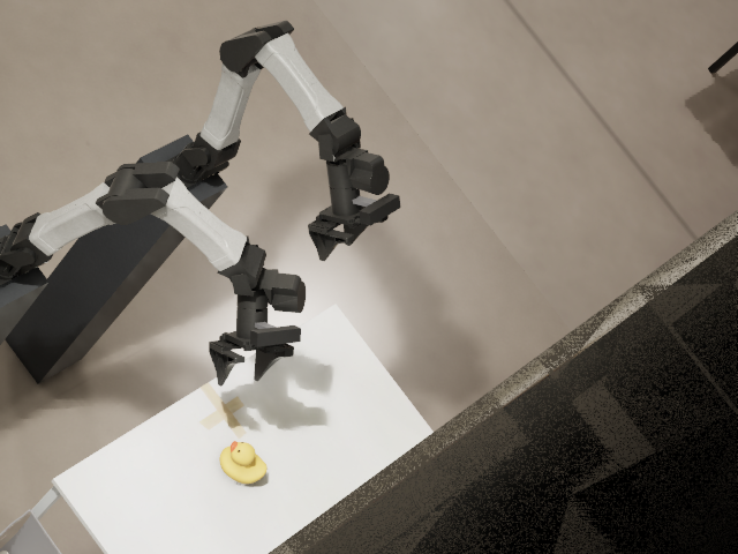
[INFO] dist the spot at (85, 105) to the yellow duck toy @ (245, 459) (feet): 5.2
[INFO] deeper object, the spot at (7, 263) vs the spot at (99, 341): spot at (99, 341)
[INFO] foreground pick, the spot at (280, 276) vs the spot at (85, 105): spot at (280, 276)
